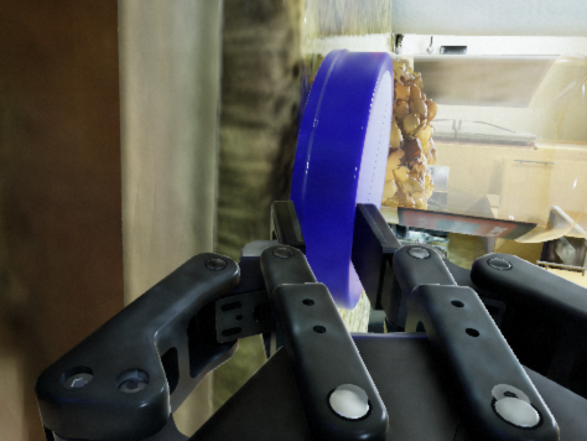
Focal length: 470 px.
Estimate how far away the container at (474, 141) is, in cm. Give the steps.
True span ~ 12.6 cm
Opposite edges: (519, 241), (520, 54)
Span in the image = sqrt((520 - 519)**2 + (241 - 54)**2) = 187 px
Distance = focal length * true span / span in the image = 470 * 12.6 / 187 = 31.7 cm
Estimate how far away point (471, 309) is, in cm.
9.6
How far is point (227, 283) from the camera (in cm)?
11.7
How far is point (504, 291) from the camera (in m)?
0.115
